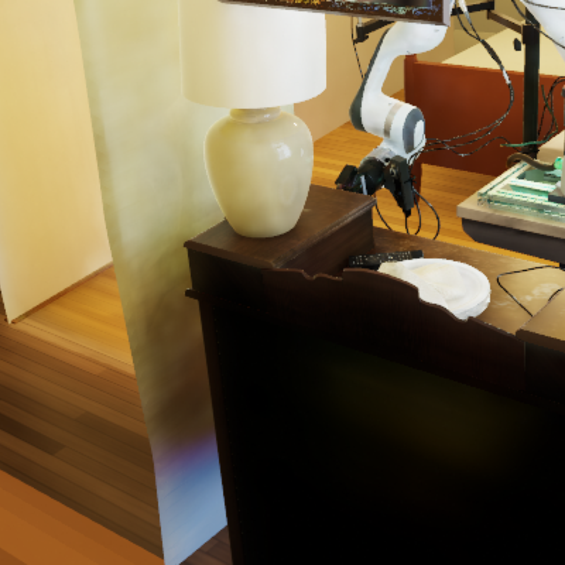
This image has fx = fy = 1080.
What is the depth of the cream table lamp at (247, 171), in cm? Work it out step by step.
True size ~ 21.5 cm
Endpoints: (206, 171), (311, 171)
Size in pixels = 311 - 206 = 105 px
Distance = focal length * true size / size in pixels = 1080 * 21.5 / 105 = 221.1 cm
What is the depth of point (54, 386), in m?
3.709
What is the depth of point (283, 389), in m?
2.287
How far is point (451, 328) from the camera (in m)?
1.893
